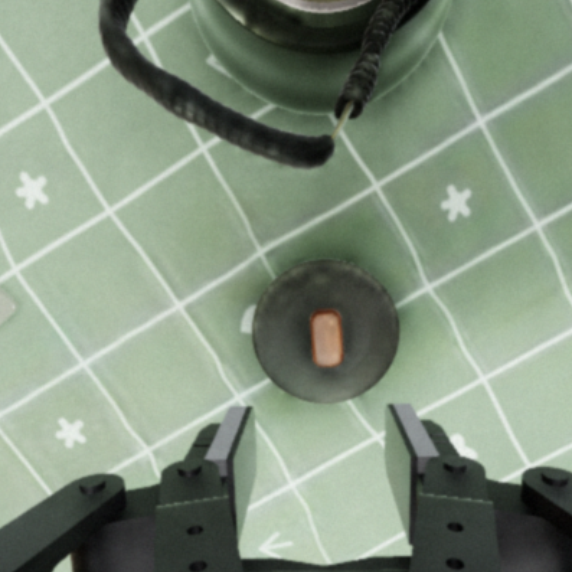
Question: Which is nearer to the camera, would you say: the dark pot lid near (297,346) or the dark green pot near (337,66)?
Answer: the dark green pot

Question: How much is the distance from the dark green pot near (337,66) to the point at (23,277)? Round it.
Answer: 0.15 meters

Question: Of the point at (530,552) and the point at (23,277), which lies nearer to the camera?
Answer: the point at (530,552)

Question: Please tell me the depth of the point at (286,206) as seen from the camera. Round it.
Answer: 0.22 meters

